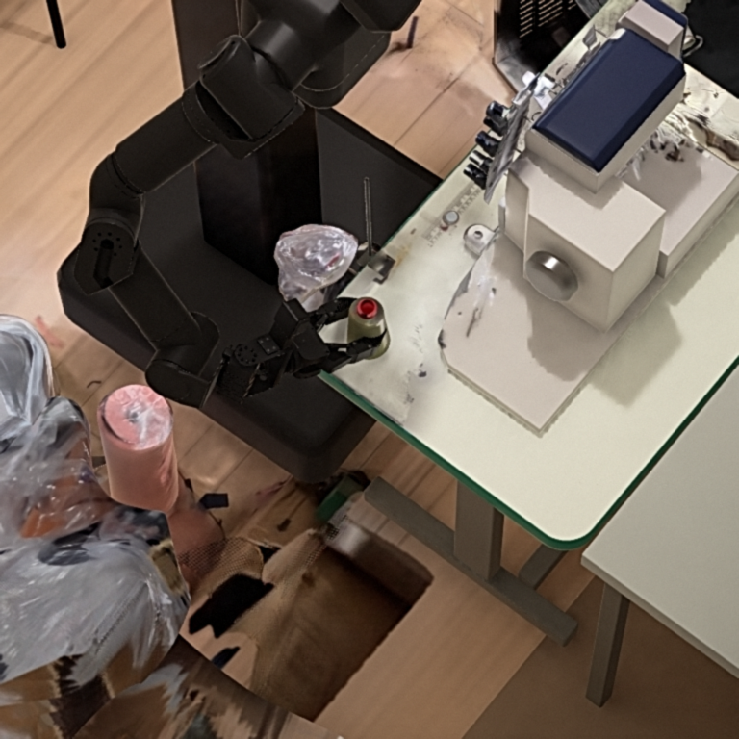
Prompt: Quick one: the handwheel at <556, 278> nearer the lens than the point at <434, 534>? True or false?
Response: true

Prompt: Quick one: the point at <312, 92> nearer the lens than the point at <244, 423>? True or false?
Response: true

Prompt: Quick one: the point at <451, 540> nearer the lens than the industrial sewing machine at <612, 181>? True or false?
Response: false

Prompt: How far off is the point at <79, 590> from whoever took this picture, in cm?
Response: 469 centimeters

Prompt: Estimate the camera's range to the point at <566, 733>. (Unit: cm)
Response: 503 centimeters

